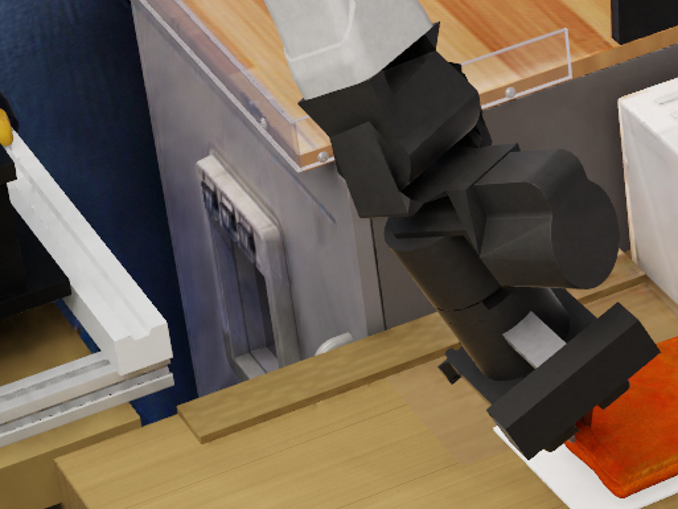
How far is the light brown wooden table at column 237, row 406 from where the picture was taken?
1. 4.39 meters
2. 2.14 meters
Answer:
2
Judging by depth only, is the spot at pixel column 184, row 504 nearer to the viewer than the spot at pixel column 173, row 111?
1. Yes
2. No
Answer:
1
Give the depth of the spot at pixel column 358, row 241 relative to the camera.
1. 2.15 meters
2. 3.85 meters
3. 6.91 meters
Answer:
1
Estimate the true distance between the spot at pixel column 173, row 111 and the spot at pixel column 271, row 234.
1. 0.18 meters
2. 0.09 meters
Answer:
1
How far is the spot at pixel column 15, row 366 from where the picture was taken?
1. 0.78 meters
2. 1.55 meters
3. 2.20 meters
4. 1.10 meters
Answer:
3
Measure the light brown wooden table at column 237, row 406 to the spot at pixel column 358, row 241, straight line.
1. 0.06 meters
2. 0.12 meters
Answer:
2
Give me the depth of the spot at pixel column 673, row 271.
1. 2.17 meters
2. 1.23 meters
Answer:
1
